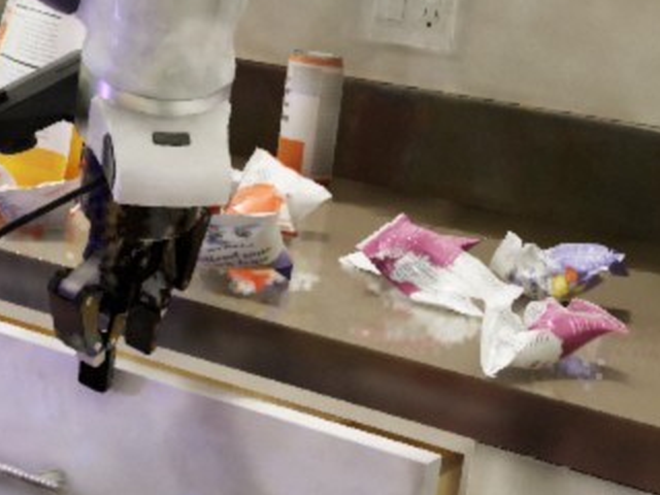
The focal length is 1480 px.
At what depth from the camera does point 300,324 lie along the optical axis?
3.212ft

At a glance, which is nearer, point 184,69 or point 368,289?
point 184,69

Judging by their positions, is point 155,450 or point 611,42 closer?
point 155,450

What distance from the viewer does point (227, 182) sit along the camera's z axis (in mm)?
806

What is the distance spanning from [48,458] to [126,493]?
0.067 metres

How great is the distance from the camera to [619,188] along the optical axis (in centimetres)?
149.8

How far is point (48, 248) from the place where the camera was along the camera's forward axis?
110.2 cm

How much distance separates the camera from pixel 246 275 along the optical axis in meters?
1.102

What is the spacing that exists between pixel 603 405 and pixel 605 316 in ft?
0.295

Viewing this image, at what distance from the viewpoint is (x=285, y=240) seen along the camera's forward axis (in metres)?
1.252

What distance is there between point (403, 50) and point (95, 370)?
76.1cm

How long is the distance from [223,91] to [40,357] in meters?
0.260

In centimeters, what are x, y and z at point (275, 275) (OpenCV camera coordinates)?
(-4.1, 2.1, 111.5)

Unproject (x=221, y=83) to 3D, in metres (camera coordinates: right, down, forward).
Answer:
(-0.061, -0.092, 0.831)

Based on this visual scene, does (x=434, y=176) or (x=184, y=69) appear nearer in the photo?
(x=184, y=69)

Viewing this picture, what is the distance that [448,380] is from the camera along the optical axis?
0.920 meters

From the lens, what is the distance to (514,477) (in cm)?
91.4
